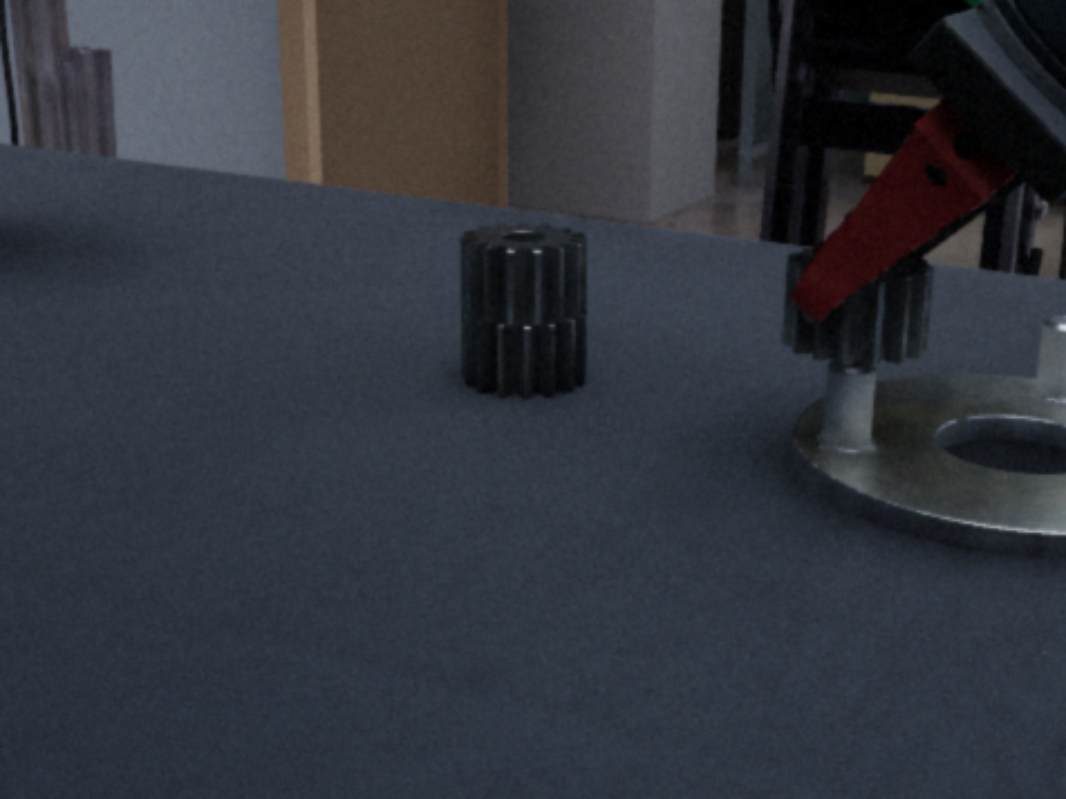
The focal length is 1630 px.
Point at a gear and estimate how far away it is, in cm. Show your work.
Pixel: (527, 276)
Edges: (461, 275), (586, 275)
Size in pixels = 586 - 461 = 125 px
Real size: about 4.2 cm
Distance = focal length * real size / size in pixels = 1630 * 4.2 / 125 = 54.8 cm
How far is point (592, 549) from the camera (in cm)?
42.8
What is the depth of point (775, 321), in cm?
64.2
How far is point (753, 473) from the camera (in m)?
0.484
